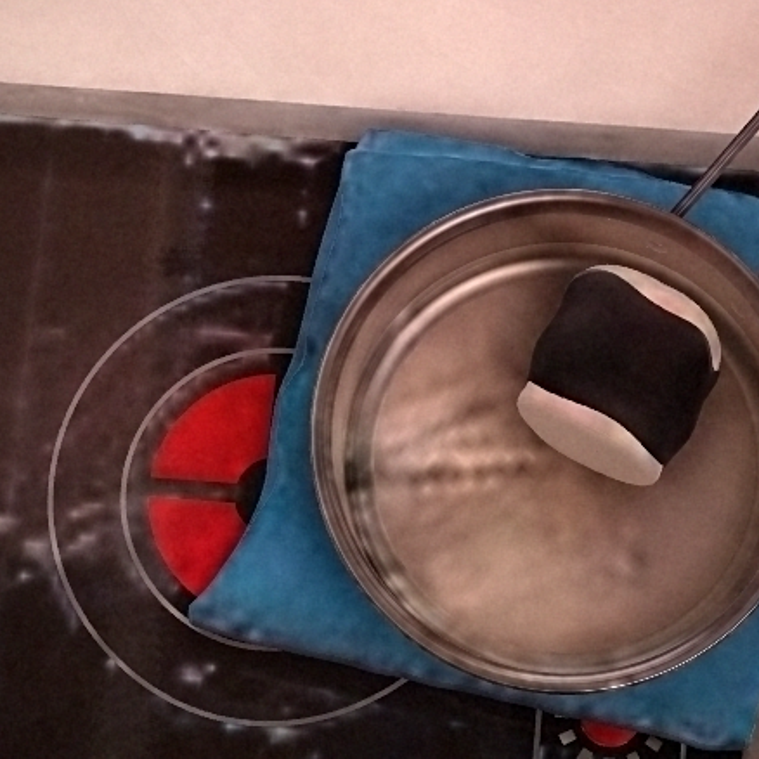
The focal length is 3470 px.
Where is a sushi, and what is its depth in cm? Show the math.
Location: (607, 409)
Edges: (577, 461), (665, 284)
Span in the image = √((665 - 577)² + (461 - 284)²) = 198 px
Physical span ≈ 3.9 cm
Depth = focal length · physical span / span in the image = 3470 · 3.9 / 198 = 68.3 cm
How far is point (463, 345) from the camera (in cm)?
69.3
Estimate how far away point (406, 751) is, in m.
0.682
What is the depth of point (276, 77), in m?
0.720
